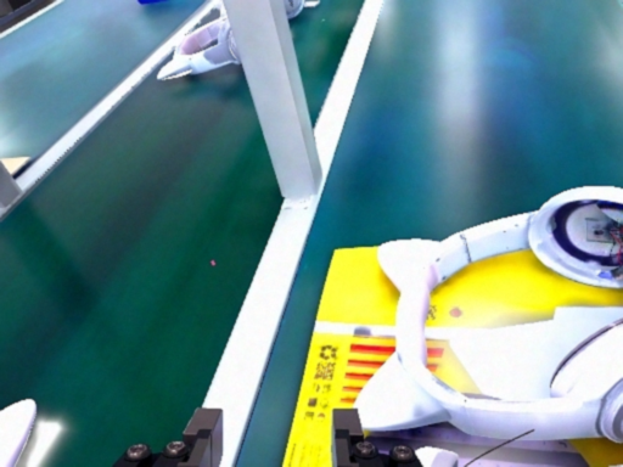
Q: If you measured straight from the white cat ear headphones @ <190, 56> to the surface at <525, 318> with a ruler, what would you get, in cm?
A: 72.6 cm
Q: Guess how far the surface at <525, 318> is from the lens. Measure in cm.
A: 38.6 cm
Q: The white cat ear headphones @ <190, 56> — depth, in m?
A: 0.880 m
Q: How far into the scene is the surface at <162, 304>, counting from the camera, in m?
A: 0.484 m
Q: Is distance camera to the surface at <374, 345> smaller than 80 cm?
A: yes
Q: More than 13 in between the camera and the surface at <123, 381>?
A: yes
